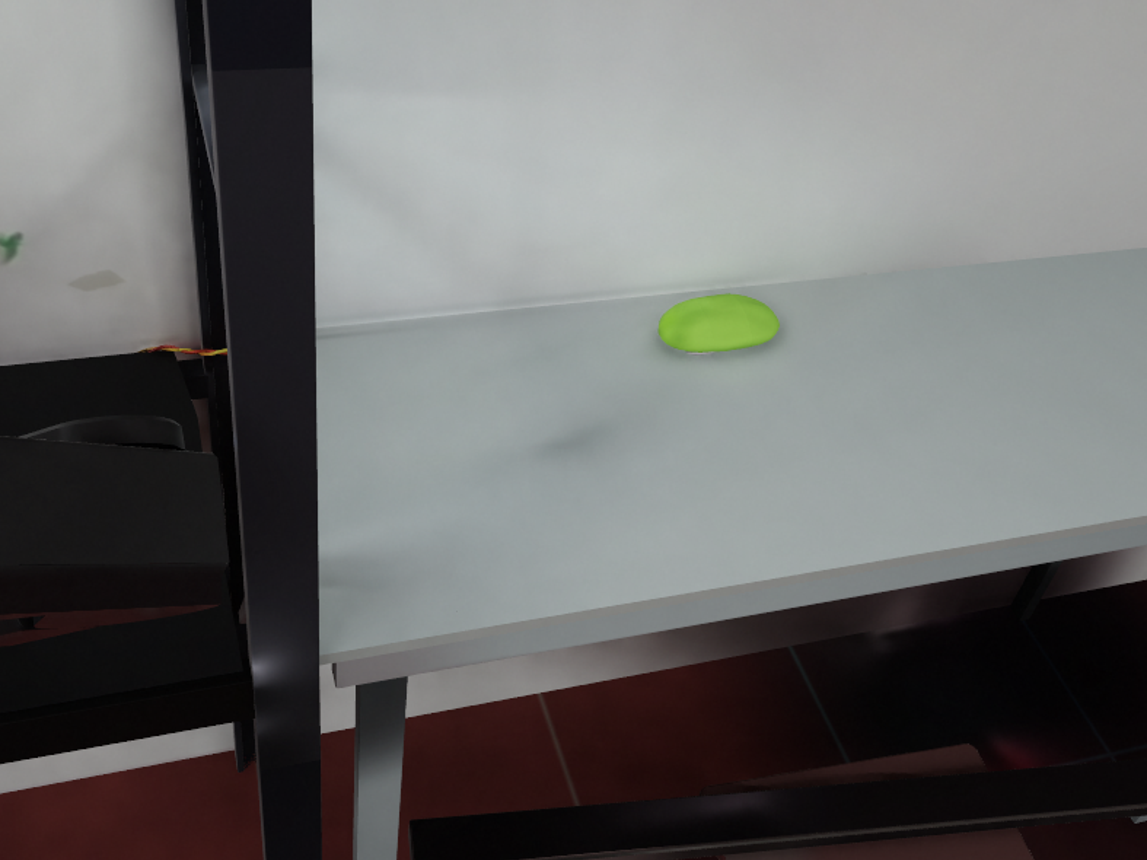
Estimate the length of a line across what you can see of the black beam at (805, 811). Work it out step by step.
True size ≈ 6.2 cm
Endpoints: (803, 787), (808, 846)
Apparent size = √((808 - 803)² + (846 - 787)²) = 59 px
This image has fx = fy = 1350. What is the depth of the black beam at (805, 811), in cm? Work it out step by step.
Depth = focal length × true size / apparent size = 1350 × 6.2 / 59 = 141.9 cm
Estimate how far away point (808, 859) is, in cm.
142.3
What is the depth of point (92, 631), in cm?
105.4
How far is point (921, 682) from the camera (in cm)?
204.7
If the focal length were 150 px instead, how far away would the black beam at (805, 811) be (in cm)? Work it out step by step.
Depth = focal length × true size / apparent size = 150 × 6.2 / 59 = 15.8 cm
